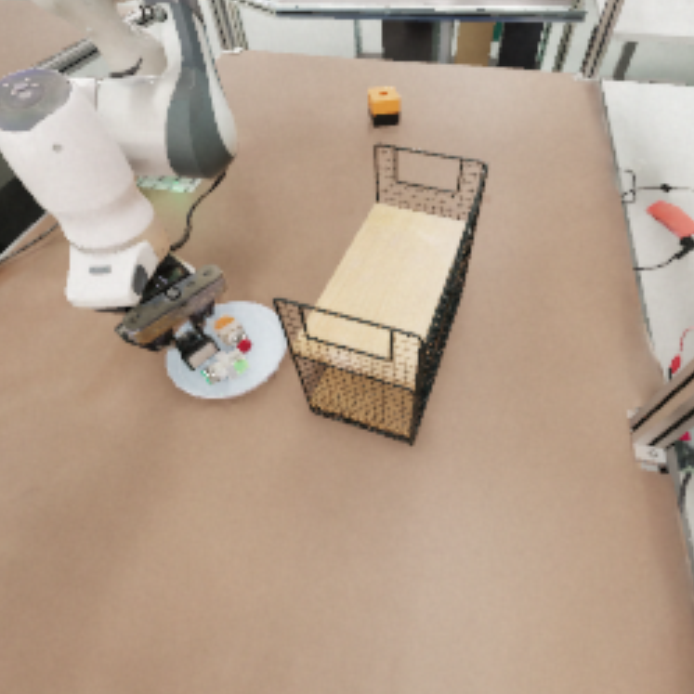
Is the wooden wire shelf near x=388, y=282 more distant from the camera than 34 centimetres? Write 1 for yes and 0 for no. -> 1
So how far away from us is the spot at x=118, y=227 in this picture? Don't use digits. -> forty-four centimetres
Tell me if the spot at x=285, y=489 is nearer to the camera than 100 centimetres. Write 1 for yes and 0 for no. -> 1
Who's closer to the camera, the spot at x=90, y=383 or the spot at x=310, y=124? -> the spot at x=90, y=383
